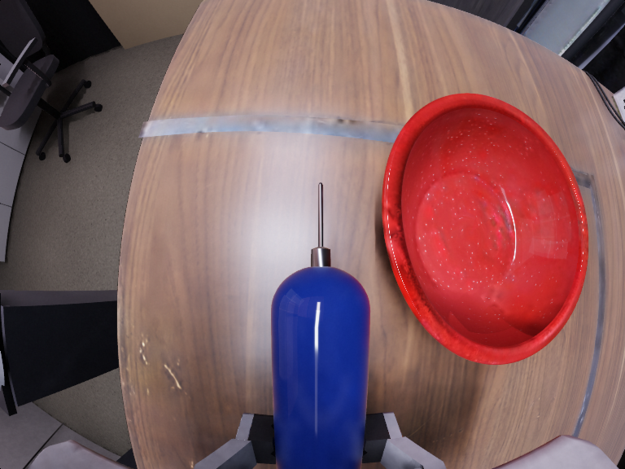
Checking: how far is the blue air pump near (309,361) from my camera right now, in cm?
7.6 cm
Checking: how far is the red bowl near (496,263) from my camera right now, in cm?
16.7 cm
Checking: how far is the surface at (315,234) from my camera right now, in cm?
17.3 cm
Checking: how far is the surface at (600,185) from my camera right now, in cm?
18.1 cm
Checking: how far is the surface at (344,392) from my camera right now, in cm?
7.5 cm
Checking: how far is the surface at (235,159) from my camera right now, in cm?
18.1 cm
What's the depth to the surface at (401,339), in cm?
16.2 cm
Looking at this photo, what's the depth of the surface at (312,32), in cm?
20.2 cm
